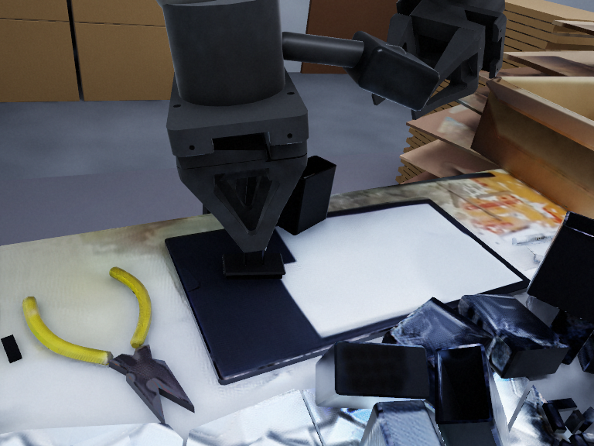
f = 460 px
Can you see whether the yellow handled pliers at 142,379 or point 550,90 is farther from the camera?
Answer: Farther: point 550,90
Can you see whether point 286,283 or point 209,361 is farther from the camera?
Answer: Farther: point 286,283
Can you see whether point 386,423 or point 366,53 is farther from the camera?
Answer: Farther: point 366,53
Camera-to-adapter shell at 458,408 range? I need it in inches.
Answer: Depth: 9.4 in.
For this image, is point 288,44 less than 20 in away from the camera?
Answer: Yes.
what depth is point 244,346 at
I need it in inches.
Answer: I'd estimate 10.5 in.
